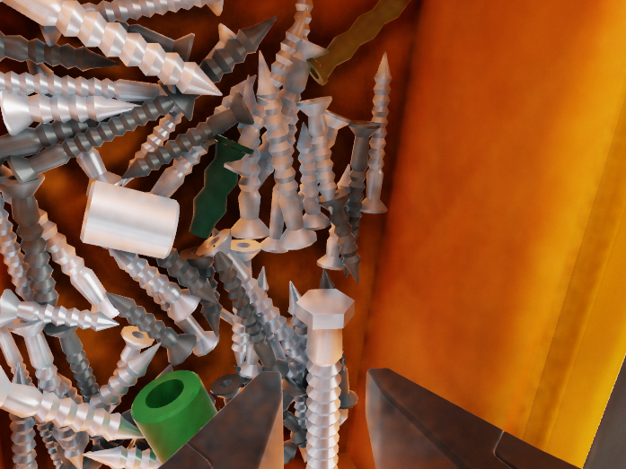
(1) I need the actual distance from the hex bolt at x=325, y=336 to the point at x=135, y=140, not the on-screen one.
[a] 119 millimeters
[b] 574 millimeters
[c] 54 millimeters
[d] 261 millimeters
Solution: c
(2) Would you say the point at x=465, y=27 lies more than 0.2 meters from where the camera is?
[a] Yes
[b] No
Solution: b
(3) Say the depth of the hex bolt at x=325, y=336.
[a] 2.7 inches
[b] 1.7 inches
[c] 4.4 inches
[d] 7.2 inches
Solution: c
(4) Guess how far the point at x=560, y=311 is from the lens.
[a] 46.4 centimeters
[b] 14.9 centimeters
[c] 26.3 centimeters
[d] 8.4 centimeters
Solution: d
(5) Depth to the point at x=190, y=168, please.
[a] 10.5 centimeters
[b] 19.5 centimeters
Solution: a
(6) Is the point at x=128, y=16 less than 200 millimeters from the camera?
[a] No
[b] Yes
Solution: b
